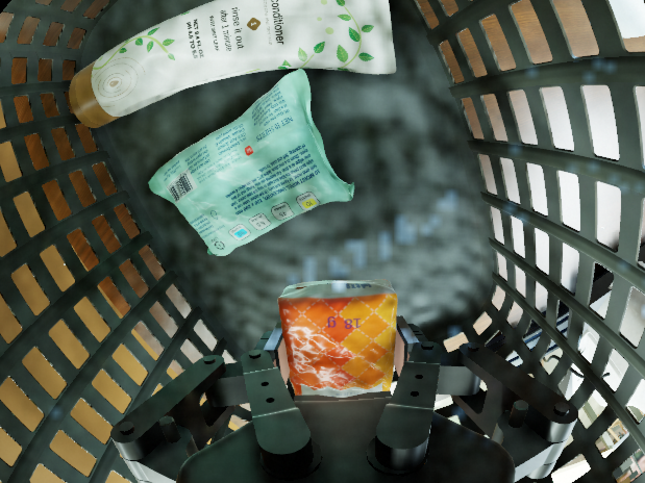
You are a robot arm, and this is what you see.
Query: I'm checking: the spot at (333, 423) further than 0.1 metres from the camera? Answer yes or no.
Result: no
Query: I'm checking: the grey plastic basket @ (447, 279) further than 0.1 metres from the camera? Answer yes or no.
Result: yes
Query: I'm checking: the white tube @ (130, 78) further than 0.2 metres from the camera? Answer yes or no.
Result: no
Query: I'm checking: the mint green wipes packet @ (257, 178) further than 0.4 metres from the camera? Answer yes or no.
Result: no
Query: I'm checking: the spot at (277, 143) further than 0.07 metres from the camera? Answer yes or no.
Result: yes
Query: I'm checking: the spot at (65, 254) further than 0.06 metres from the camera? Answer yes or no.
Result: yes
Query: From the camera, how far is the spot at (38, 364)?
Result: around 0.149 metres
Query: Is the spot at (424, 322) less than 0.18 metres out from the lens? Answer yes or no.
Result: no
